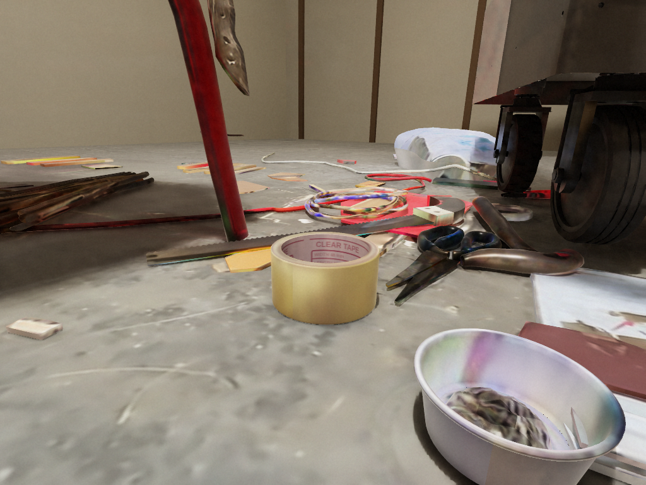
In camera coordinates, point (339,303) has a depth of twenty-nine centimetres.
Straight-line distance, the clear tape roll at (322,292) to the handsaw at (438,215): thirty-three centimetres.
distance from point (115,314) to the dark red bar at (206,71) is roughly thirty centimetres
